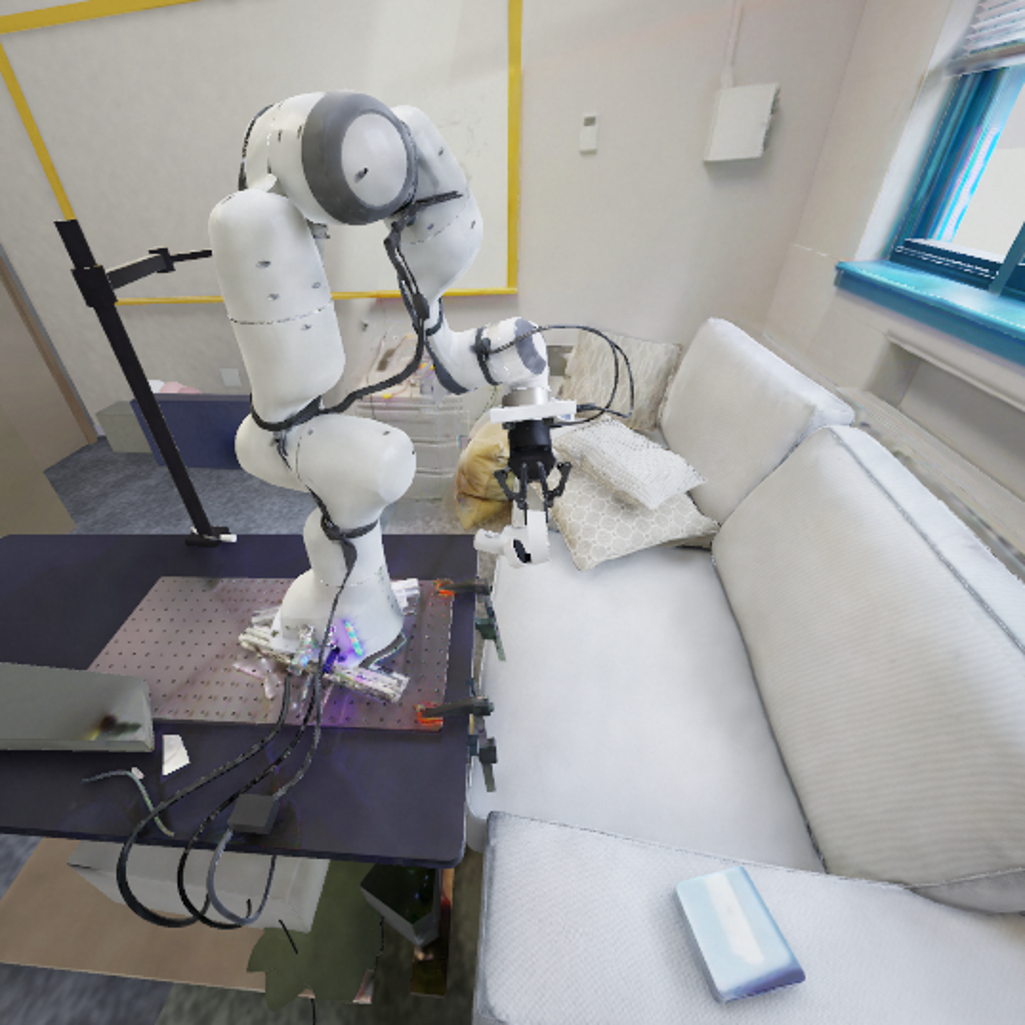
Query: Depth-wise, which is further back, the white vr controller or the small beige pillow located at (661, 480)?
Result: the small beige pillow
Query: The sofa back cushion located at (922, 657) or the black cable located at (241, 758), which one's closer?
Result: the black cable
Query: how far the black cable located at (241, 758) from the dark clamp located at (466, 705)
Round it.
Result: 12 inches
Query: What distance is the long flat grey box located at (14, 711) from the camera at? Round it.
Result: 29 inches
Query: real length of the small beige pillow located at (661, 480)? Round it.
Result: 14 inches
